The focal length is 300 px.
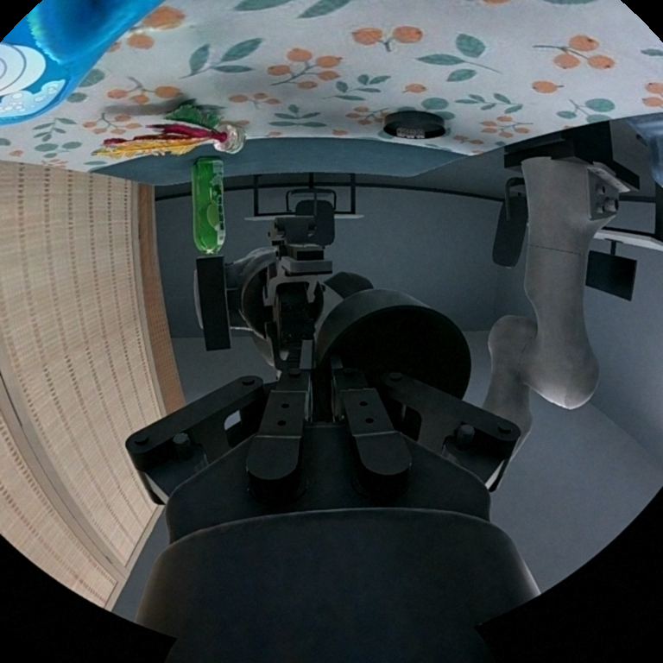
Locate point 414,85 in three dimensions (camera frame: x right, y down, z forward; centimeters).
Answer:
(8.3, -24.4, 22.4)

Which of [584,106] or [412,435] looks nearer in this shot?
[412,435]

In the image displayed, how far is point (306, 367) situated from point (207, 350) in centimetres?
18.6

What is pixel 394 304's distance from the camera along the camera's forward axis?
4.93 inches

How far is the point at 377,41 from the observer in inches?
5.96

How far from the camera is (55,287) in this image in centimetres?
42.3

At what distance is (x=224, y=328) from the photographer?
0.28m

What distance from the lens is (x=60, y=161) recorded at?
0.913ft

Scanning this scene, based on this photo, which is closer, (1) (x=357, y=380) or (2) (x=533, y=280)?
(1) (x=357, y=380)

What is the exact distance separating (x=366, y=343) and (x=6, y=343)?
0.59 meters

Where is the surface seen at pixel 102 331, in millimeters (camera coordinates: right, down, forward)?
(-545, -1, 578)

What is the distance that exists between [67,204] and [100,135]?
30.0 cm

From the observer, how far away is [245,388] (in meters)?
0.11

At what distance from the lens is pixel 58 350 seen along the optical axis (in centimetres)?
43.6

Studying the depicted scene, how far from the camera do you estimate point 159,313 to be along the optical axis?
823mm

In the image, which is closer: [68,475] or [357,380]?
[357,380]

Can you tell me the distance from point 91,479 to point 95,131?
693 mm
